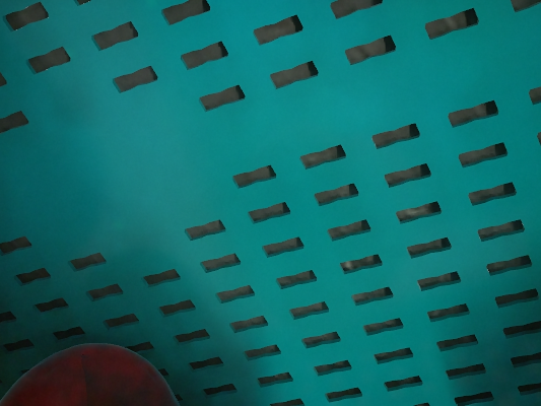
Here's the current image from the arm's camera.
Prompt: What's the z-distance of the teal plastic basket located at 167,146 from the camera, in millimeters? Leave out the unit.
Response: 133

Prompt: What's the z-distance of the point at 269,47 from the camera, in millimeters? Leave out the unit.
Response: 120

Prompt: What's the z-distance of the point at 353,1 from the camera, in millimeters? Leave out the unit.
Response: 117

